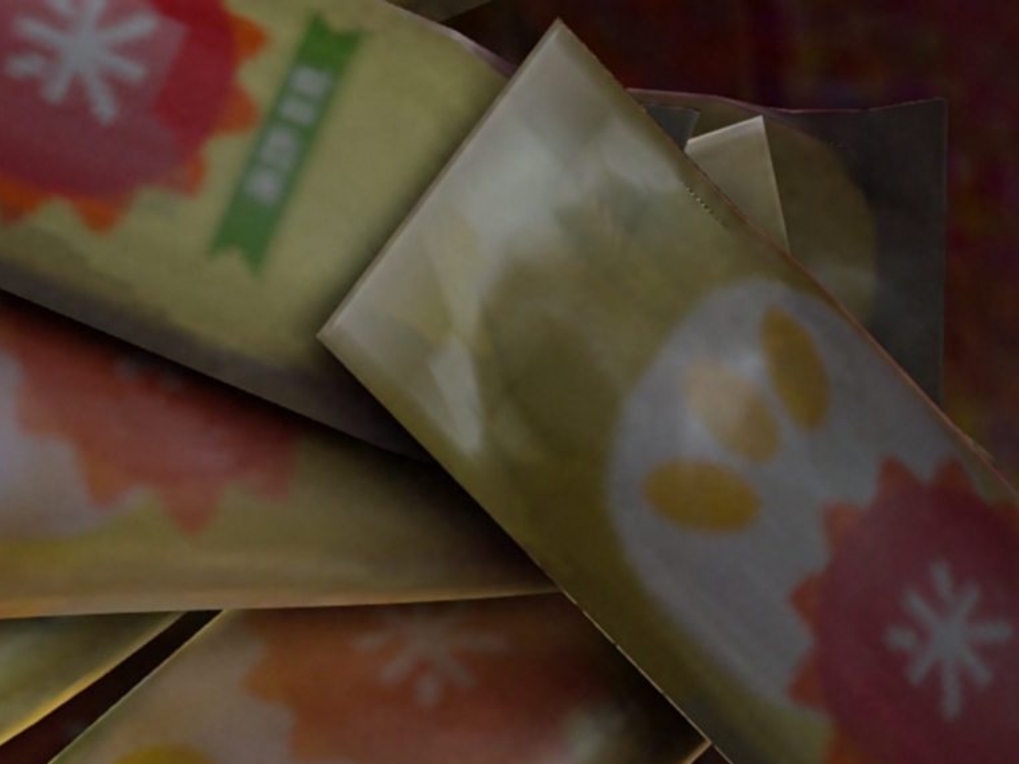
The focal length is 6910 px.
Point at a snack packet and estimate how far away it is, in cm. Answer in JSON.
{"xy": [524, 369], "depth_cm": 57.4}
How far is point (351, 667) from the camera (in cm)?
59.5
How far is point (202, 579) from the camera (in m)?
0.584
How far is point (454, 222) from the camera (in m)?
0.573
